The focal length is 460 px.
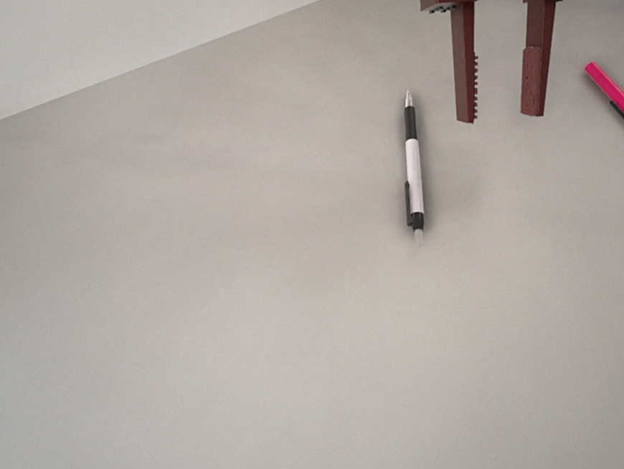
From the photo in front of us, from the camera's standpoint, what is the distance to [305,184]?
0.36 meters

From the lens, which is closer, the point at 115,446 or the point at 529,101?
the point at 115,446

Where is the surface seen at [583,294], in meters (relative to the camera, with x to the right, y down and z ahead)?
(0.179, 0.040, 0.298)

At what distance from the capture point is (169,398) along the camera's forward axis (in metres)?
0.29

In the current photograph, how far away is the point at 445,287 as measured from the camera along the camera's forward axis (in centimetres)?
31.0

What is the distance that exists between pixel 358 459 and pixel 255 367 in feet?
0.27

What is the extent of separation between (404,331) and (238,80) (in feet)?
0.88

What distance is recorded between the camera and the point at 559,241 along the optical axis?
31.7 centimetres

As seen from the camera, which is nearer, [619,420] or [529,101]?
[619,420]

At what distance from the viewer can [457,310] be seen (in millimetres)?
302

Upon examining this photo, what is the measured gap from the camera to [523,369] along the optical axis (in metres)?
0.28

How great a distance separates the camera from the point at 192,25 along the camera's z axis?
1.60 meters

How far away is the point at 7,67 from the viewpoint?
1577 mm

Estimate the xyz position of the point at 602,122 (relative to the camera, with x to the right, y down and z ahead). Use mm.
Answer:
(235, -91, 360)

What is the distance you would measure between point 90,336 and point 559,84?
0.42m

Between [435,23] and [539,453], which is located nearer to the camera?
[539,453]

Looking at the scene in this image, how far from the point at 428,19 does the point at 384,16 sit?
43 mm

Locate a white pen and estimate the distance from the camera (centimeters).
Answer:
[414, 203], 33.1 centimeters
